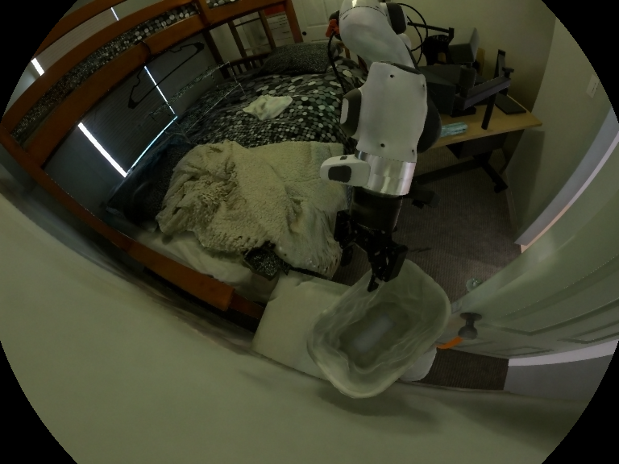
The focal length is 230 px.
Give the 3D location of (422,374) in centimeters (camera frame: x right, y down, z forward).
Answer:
(51.4, 64.6, 79.4)

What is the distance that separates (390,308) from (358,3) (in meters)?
0.758

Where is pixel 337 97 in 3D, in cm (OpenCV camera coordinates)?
(16.7, -80.5, 118.6)

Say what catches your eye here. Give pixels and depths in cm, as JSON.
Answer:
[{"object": "dark speckled pillow", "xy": [288, 59], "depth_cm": 141.6}, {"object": "white cloth", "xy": [267, 109], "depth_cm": 114.6}, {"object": "cream blanket", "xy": [236, 214], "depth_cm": 75.6}, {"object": "white bin", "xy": [367, 363], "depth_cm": 51.4}, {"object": "black clothes hanger", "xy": [131, 105], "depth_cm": 63.2}]

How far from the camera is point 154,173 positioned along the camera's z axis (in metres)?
0.914

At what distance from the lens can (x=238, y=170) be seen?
0.793 meters

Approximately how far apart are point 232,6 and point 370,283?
61.48 inches

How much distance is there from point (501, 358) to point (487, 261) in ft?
2.193

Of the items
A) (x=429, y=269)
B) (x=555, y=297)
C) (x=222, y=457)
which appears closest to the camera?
(x=222, y=457)

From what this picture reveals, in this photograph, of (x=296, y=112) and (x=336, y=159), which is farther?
(x=296, y=112)

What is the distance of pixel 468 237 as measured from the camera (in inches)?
51.88

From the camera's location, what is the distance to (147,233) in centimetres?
94.1

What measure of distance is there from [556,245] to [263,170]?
2.798 ft

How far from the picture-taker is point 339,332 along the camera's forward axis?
21.25 inches

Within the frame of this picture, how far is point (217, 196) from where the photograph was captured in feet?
2.619

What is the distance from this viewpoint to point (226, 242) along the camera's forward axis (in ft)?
2.371

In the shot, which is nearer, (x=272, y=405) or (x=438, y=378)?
(x=272, y=405)

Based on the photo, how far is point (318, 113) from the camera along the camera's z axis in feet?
3.630
